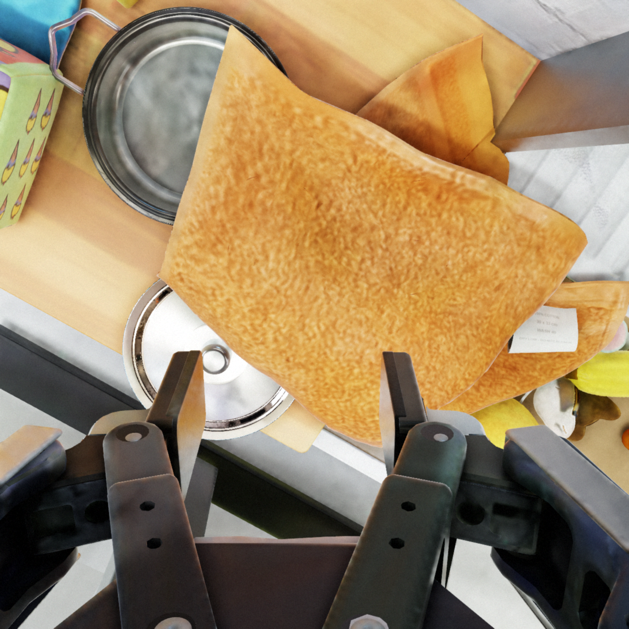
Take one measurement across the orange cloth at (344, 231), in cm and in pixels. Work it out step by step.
Real size ≈ 17.6 cm
Edge pixels: (198, 317), (493, 144)
Apparent size = √((493 - 198)² + (317 - 144)²) = 342 px
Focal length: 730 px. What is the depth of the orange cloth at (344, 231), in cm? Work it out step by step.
Distance from the camera = focal length · real size / apparent size = 730 · 17.6 / 342 = 37.6 cm
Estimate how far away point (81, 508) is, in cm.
14.0
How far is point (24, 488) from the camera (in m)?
0.13
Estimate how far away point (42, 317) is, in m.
0.97
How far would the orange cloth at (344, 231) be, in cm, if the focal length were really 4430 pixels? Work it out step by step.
Distance from the camera = focal length · real size / apparent size = 4430 · 17.6 / 342 = 228.0 cm
